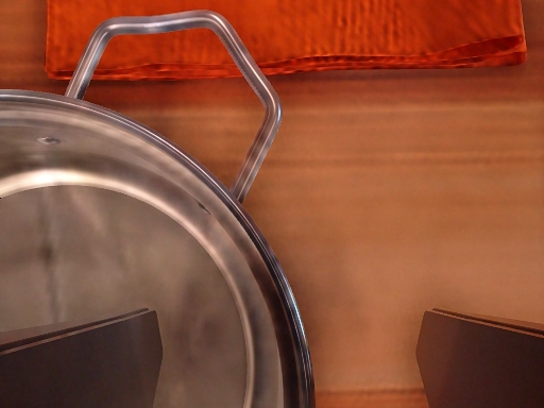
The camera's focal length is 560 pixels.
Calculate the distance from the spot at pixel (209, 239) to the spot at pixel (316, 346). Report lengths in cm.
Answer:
Roughly 3.1 cm.
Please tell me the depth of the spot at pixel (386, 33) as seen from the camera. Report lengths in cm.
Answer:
Roughly 11.2 cm.
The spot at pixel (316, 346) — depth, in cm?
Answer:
Roughly 11.3 cm.
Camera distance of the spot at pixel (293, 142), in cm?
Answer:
Roughly 11.9 cm.
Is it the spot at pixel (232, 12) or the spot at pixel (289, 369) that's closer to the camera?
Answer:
The spot at pixel (289, 369).
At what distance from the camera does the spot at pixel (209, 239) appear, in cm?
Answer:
Roughly 11.4 cm.
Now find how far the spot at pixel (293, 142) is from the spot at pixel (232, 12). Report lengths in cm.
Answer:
Roughly 2.9 cm.
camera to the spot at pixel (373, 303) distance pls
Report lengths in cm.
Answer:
Roughly 11.5 cm.
